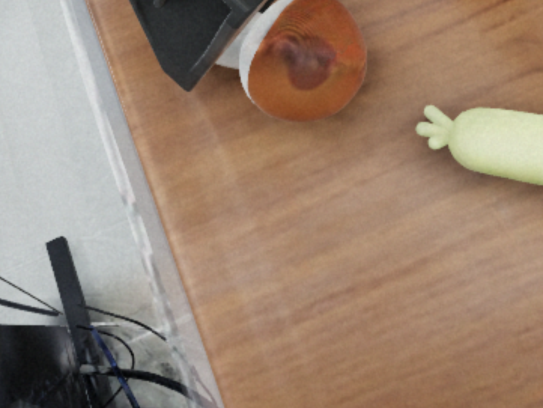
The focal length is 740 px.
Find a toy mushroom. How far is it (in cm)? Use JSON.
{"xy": [297, 45], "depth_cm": 22.1}
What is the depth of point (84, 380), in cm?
89.9
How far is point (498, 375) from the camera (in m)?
0.213
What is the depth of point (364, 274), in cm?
23.2
